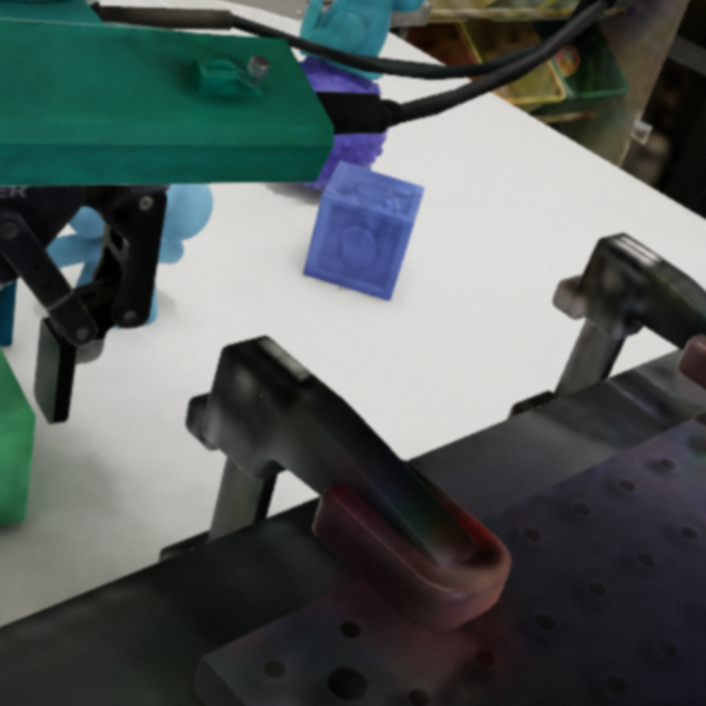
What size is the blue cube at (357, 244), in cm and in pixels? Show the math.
True size: about 7.3 cm
Edges: (344, 287), (379, 173)
Size in the image = sqrt((379 - 344)^2 + (287 - 173)^2) = 119 px
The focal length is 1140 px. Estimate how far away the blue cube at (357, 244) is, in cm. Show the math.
Depth = focal length * true size / size in the image = 1140 * 7.3 / 119 = 69.9 cm
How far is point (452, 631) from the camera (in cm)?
29.9
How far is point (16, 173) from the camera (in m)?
0.277
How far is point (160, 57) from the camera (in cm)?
30.2
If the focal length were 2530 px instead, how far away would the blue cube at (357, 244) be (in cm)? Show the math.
Depth = focal length * true size / size in the image = 2530 * 7.3 / 119 = 155.2 cm
